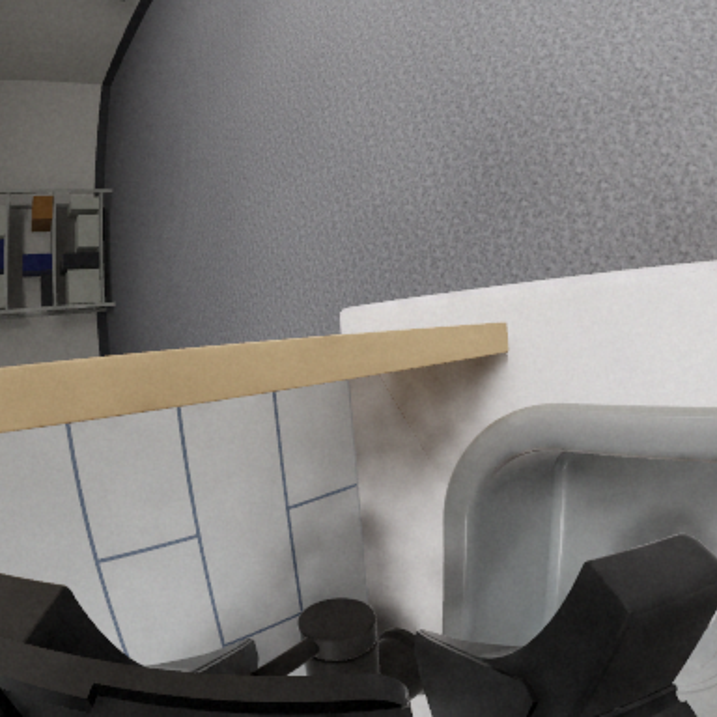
Input: What forward distance along the tool axis separates the fingertips from the surface at (129, 417), in cm?
Output: 2 centimetres
Input: Lateral offset, tool tip to the surface at (129, 417), in cm?
Output: left by 6 centimetres
Input: Which direction and how far sideways to align the fingertips with the surface at (508, 583), in cm?
Output: right by 7 centimetres
Input: What's the distance between the gripper's fingertips and the surface at (366, 424), in cm?
Output: 9 centimetres
